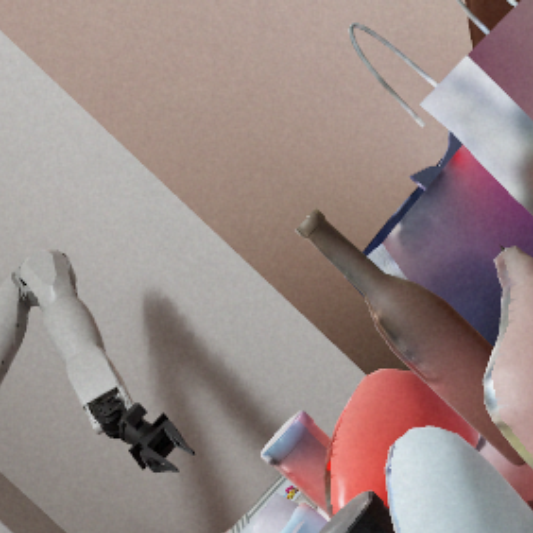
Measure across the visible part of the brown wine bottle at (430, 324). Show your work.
Physical span: about 7.3 cm
Edge pixels: (399, 358), (449, 304)
Span in pixels = sqrt((449 - 399)^2 + (358 - 304)^2) = 74 px
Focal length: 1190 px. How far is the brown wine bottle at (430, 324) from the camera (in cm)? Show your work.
Depth = focal length * physical span / span in pixels = 1190 * 7.3 / 74 = 117.4 cm
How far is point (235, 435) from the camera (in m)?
3.245
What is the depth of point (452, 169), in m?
1.335
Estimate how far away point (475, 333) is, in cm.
117.5
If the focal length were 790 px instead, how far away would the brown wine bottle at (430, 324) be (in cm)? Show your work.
Depth = focal length * physical span / span in pixels = 790 * 7.3 / 74 = 77.9 cm
